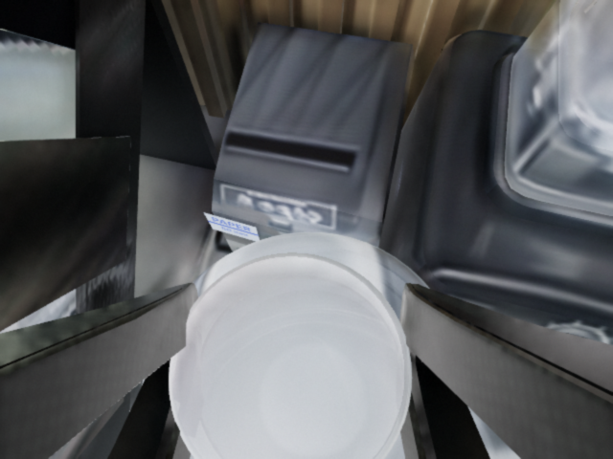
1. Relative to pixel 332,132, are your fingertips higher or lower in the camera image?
lower
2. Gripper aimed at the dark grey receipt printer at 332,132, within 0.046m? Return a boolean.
true
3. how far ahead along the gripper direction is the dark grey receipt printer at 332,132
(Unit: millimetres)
213mm
